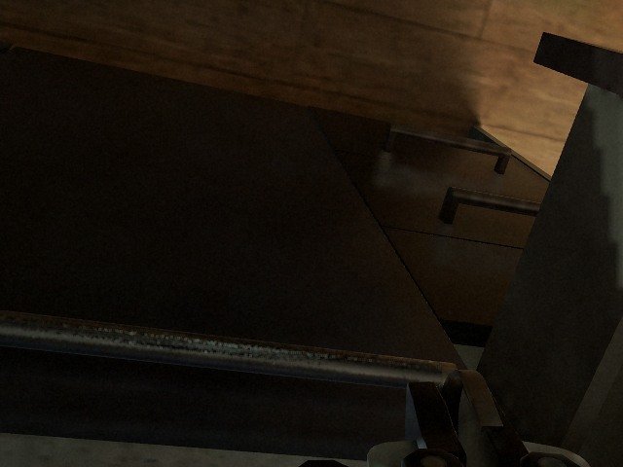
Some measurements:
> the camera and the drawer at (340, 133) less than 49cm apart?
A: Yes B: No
B
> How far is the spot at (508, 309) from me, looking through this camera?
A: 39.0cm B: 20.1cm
A
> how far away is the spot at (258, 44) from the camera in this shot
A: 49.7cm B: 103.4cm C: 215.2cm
B
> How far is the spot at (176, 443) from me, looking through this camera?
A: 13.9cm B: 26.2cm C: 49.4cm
B
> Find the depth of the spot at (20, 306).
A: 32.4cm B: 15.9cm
A
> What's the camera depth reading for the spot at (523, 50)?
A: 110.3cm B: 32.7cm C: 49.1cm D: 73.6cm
A
